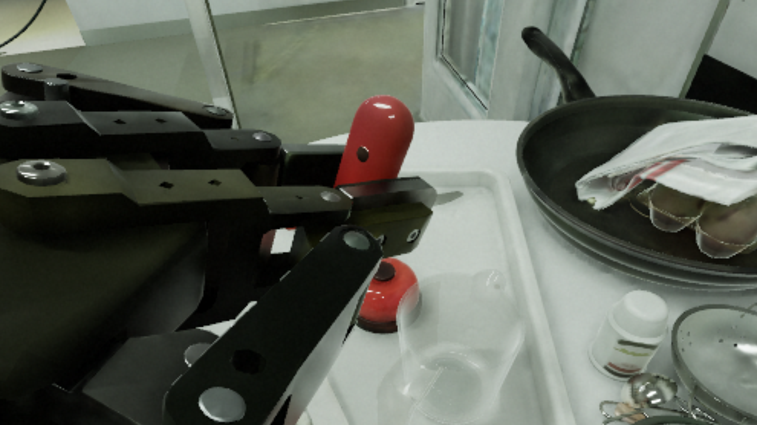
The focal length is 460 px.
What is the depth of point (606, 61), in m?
1.04
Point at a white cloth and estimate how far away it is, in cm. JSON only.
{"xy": [731, 165], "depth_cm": 39.3}
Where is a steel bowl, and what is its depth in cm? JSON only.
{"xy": [711, 361], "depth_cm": 35.6}
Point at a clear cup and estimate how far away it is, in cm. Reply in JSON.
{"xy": [448, 375], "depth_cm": 28.0}
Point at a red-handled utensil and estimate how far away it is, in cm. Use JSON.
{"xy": [376, 149], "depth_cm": 12.8}
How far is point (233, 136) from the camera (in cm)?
12.5
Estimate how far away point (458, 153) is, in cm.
61.6
